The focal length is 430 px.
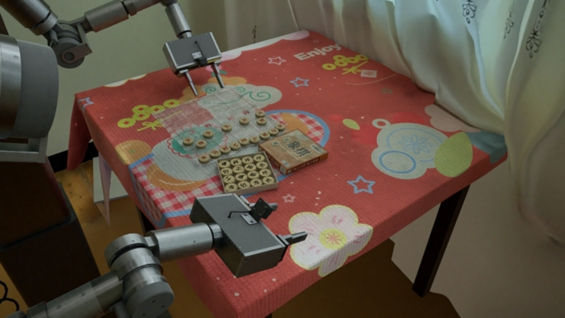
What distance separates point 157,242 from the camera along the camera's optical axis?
0.589 meters

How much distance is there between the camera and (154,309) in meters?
0.532

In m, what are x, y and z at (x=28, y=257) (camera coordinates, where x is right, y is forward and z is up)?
(-0.519, 0.873, -0.201)

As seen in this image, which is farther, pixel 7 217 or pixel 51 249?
pixel 51 249

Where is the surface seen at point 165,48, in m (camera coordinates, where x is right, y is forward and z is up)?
(-0.340, 1.241, 0.321)

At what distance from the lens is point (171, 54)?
4.028ft

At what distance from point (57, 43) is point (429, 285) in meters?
1.433

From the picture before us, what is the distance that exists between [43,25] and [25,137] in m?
0.802

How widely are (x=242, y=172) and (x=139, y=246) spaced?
45.2 centimetres

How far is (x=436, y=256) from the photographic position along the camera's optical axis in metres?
1.458

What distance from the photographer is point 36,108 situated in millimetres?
388

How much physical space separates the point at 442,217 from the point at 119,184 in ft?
4.832

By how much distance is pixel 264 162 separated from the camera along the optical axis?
3.381 ft

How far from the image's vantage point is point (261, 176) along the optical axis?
0.993 metres

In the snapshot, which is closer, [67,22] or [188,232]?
[188,232]

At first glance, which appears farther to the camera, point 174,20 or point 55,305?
point 174,20

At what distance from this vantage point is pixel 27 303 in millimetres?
938
